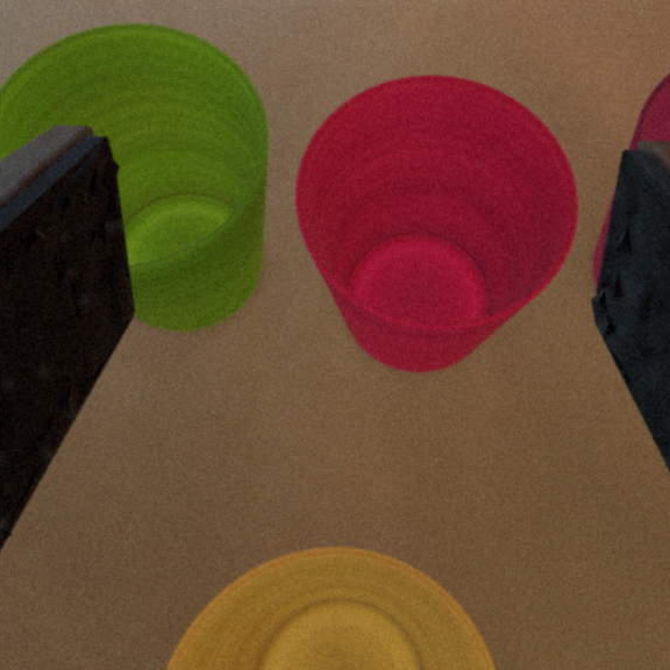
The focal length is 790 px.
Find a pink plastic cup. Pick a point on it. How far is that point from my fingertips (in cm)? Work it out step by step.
Where the fingertips would meet: at (369, 233), depth ≈ 9.3 cm
Pink plastic cup: at (441, 239), depth ≈ 29.2 cm
Ahead = object depth - fingertip depth = 29.2 - 9.3 = 19.9 cm
Right of the fingertips ≈ 1.6 cm
Down from the fingertips ≈ -2.4 cm
Straight-line distance = √(ahead² + right² + down²) = √(19.9² + 1.6² + (-2.4)²) = 20.1 cm
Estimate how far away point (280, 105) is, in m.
0.31
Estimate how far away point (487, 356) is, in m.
0.28
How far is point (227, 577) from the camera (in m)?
0.26
